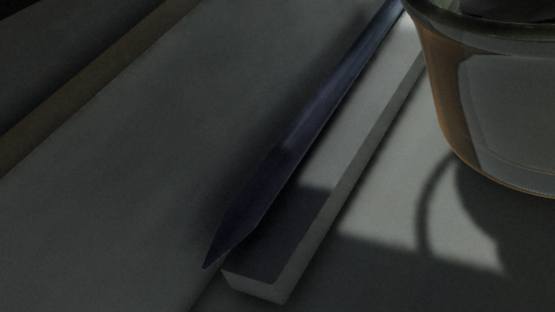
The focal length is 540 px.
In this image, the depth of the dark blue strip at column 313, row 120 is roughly 154 mm.
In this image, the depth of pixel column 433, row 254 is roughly 126 mm.
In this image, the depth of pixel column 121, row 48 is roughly 118 mm.
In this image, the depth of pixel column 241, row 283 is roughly 130 mm.
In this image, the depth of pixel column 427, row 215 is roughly 135 mm.
